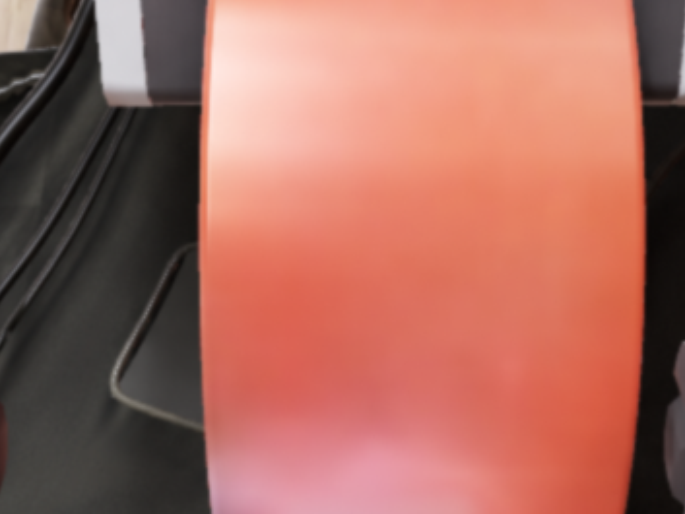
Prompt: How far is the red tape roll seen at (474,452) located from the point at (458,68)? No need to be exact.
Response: 4 centimeters

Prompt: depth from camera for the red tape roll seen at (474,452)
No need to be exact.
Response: 12 centimeters

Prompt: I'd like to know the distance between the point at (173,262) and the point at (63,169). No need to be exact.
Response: 4 centimeters

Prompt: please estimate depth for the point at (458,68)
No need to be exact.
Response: 11 centimeters

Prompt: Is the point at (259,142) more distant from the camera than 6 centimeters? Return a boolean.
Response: True

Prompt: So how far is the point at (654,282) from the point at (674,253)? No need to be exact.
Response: 1 centimeter

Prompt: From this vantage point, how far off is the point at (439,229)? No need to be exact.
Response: 11 centimeters

